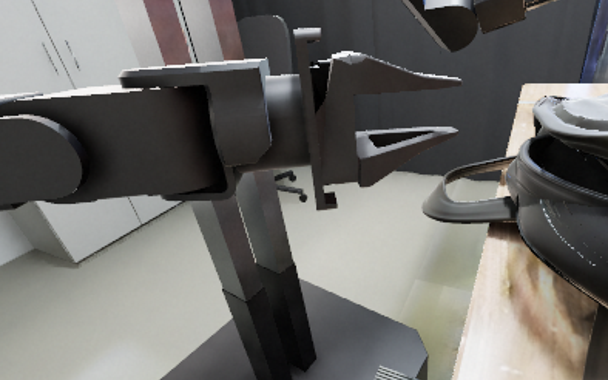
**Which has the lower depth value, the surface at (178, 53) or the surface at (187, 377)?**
the surface at (178, 53)

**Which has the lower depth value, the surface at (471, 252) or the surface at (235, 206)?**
the surface at (235, 206)

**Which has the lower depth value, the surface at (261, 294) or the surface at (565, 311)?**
the surface at (565, 311)

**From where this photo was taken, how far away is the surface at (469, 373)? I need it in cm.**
20.2 centimeters

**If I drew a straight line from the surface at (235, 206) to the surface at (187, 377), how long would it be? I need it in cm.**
63.0 centimeters

